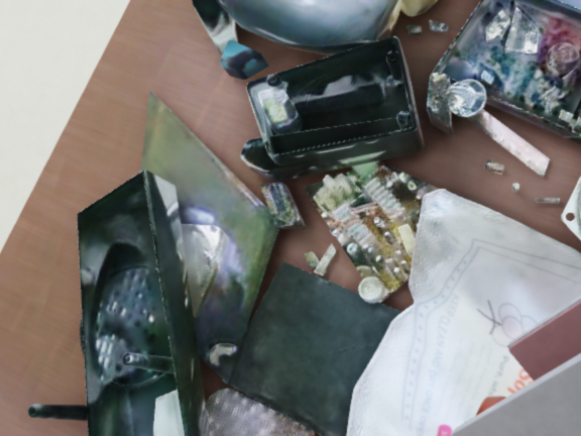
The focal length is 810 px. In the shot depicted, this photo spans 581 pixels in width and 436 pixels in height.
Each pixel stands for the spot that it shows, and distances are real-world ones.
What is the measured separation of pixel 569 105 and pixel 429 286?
15.4 centimetres

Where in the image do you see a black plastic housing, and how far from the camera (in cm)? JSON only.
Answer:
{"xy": [141, 389], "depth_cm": 55.2}

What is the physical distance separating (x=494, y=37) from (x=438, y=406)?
251 millimetres

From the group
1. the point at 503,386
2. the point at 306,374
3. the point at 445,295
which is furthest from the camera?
the point at 306,374

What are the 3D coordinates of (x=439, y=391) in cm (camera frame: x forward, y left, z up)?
(46.9, -8.6, -10.0)

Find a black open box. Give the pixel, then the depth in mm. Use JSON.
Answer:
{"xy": [363, 84], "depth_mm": 568}

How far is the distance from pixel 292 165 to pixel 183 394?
16.4 centimetres

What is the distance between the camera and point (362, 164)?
21.78 inches

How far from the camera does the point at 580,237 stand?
479 millimetres

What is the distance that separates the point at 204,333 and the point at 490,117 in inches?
9.52

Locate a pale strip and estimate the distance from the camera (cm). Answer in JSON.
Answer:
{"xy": [515, 141], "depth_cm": 53.4}

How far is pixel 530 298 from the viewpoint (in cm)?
48.2

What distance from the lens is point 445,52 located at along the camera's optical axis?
1.802ft

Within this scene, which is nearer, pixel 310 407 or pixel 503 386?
pixel 503 386

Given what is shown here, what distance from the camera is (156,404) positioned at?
0.502 meters

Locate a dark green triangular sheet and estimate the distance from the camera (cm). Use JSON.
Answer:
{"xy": [224, 306], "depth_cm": 55.5}

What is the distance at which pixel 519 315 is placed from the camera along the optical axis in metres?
0.475

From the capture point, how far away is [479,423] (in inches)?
9.32

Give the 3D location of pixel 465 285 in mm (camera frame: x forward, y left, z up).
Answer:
(493, -107, -41)

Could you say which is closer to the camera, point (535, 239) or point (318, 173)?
point (535, 239)

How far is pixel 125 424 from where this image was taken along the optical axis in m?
0.550

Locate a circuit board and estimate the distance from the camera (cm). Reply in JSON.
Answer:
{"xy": [360, 211], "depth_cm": 54.9}
